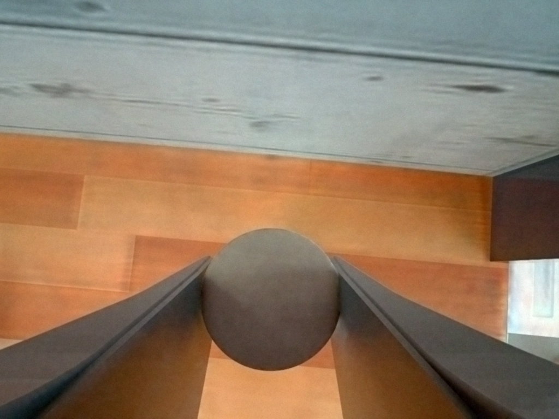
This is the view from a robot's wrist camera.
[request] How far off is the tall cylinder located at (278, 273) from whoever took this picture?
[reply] 8.4cm
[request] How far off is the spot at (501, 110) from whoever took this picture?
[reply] 12.7cm
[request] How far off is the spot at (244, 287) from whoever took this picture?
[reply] 8.4cm
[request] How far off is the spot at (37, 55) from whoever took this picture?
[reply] 11.8cm
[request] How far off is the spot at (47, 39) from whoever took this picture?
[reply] 10.8cm
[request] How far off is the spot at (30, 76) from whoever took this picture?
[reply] 13.5cm
